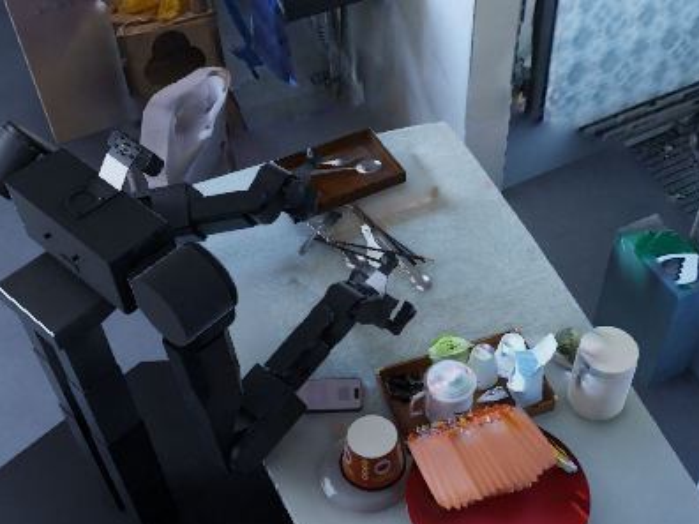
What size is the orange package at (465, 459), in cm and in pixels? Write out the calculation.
Real size ≈ 21.2 cm
Endpoints: (422, 473), (544, 435)
Size in pixels = √((544 − 422)² + (473 − 435)²) = 128 px
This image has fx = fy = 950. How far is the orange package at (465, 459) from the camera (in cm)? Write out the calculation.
Depth = focal length × real size ÷ size in pixels = 950 × 21.2 ÷ 128 = 157.3 cm
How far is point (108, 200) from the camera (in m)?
1.425
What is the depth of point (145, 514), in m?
1.898
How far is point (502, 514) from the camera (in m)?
1.574
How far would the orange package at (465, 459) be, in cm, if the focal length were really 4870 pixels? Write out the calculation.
Depth = focal length × real size ÷ size in pixels = 4870 × 21.2 ÷ 128 = 806.6 cm
